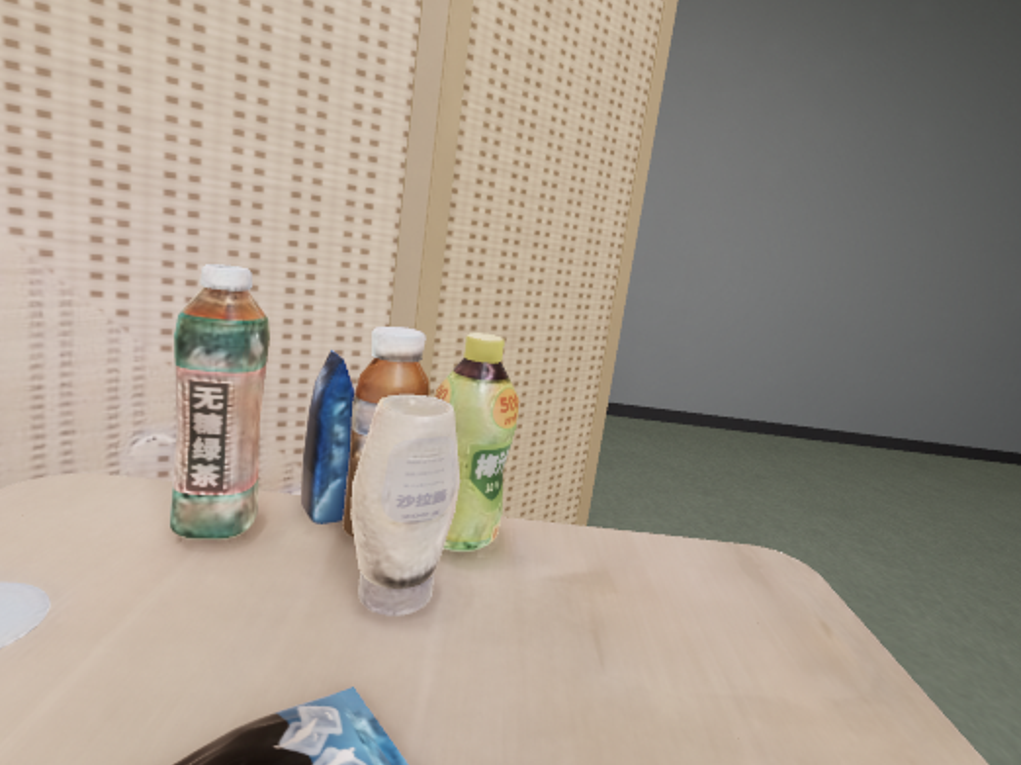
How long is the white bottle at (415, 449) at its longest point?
Looks like 12.8 cm.
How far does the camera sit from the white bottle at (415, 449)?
The camera is 37.8 cm from the white bottle at (415, 449).
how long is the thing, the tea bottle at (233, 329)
That's around 18.8 cm.
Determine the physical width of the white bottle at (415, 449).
Somewhere near 6.8 cm.
